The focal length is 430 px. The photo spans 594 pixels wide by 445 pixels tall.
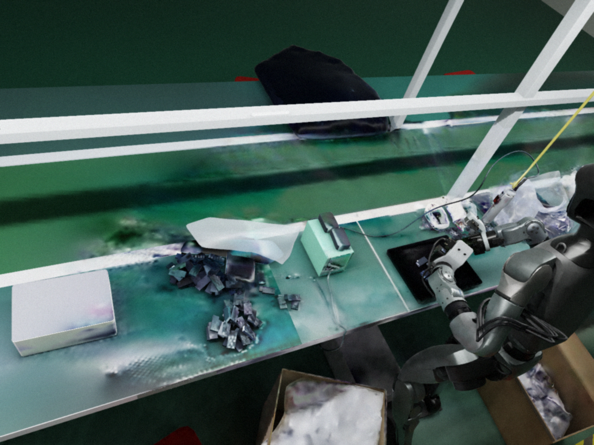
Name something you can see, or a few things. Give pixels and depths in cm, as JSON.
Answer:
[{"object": "green power box", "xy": [320, 259], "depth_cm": 117.6}, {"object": "translucent bag", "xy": [269, 247], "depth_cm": 115.0}, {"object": "cardboard box", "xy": [269, 407], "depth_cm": 141.8}, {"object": "white box", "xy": [43, 307], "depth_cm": 91.4}]

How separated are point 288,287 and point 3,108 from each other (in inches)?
41.80

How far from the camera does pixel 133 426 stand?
1517 mm

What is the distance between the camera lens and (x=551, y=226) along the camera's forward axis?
4.959ft

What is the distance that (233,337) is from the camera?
101.4cm

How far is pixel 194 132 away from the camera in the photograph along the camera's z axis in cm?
148.7

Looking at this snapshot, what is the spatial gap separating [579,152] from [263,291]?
170.7 cm

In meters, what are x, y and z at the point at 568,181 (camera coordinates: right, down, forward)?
(1.071, -0.162, 1.711)

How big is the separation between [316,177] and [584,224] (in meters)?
0.797

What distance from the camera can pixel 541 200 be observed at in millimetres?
1640

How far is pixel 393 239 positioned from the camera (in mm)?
1370

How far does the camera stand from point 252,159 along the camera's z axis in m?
1.471

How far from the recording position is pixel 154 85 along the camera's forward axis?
160.5 centimetres

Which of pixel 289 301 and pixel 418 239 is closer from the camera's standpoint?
pixel 289 301

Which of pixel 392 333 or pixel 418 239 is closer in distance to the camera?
pixel 418 239

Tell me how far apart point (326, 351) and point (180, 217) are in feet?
3.047

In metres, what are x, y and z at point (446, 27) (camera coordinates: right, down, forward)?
(0.503, -0.657, 1.459)

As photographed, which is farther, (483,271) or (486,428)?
(486,428)
